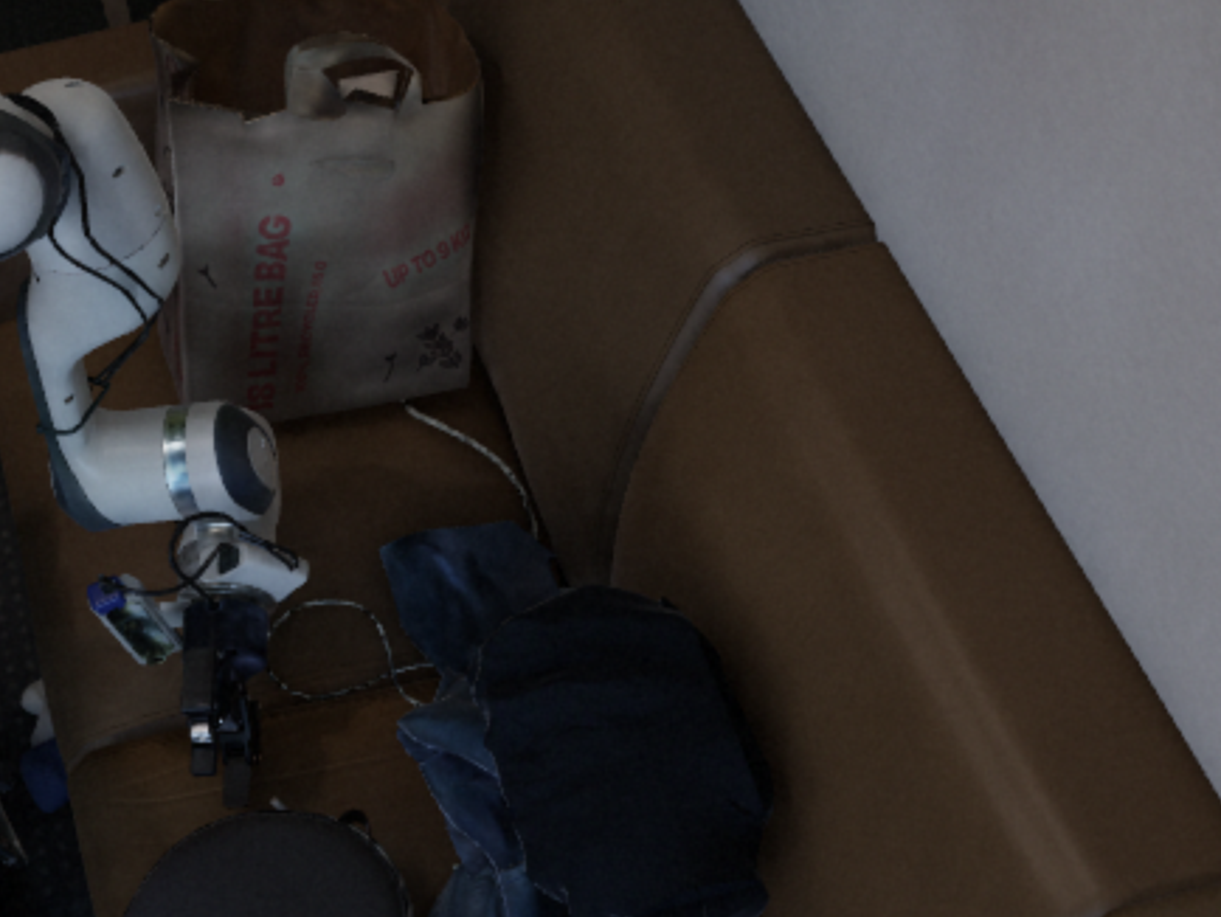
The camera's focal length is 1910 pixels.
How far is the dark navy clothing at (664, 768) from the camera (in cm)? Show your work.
Real size ≈ 18.4 cm
Edges: (513, 818), (754, 739)
Apparent size = √((754 - 513)² + (818 - 739)²) = 254 px
Distance from the camera = focal length × real size / apparent size = 1910 × 18.4 / 254 = 138.4 cm
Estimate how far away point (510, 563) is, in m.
1.822
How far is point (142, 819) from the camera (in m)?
1.711
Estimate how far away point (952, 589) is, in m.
1.291
